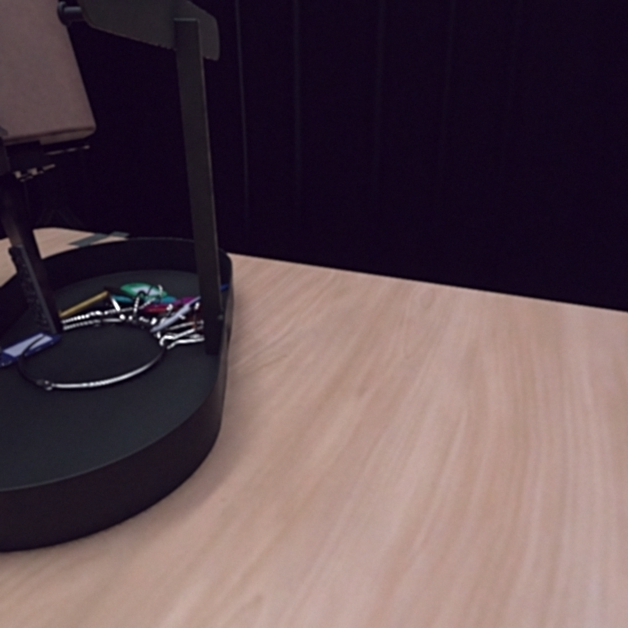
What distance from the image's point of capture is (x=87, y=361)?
0.337m

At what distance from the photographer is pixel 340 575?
0.202 m

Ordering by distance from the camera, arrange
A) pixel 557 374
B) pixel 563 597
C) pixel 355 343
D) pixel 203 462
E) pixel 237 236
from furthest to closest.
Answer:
pixel 237 236
pixel 355 343
pixel 557 374
pixel 203 462
pixel 563 597

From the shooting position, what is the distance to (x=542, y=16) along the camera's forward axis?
111.8 cm

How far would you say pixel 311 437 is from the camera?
27.3 centimetres

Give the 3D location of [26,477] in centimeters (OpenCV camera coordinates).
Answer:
(-12.7, 7.2, 24.6)

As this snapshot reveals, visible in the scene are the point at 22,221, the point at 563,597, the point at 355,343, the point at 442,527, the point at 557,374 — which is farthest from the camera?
the point at 355,343

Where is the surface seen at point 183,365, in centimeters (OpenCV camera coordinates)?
(-7.8, 3.1, 33.2)

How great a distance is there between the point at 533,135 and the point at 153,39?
1.150 meters

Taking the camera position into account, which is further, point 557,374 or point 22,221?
point 557,374

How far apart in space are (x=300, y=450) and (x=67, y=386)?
13.8 cm

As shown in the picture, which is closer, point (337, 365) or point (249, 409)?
point (249, 409)

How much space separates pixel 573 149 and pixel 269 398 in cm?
114.9

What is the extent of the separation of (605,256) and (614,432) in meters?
1.051

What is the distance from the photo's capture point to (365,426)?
28.1 cm

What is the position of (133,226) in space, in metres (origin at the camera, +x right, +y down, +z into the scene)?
(-0.661, -0.322, 2.038)

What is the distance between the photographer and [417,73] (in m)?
1.366

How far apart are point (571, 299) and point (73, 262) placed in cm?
114.2

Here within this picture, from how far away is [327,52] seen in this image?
1451 millimetres

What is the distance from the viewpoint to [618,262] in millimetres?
1180

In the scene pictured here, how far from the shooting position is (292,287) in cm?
44.5

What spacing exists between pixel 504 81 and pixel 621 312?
102.2 cm

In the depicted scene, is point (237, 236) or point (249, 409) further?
point (237, 236)
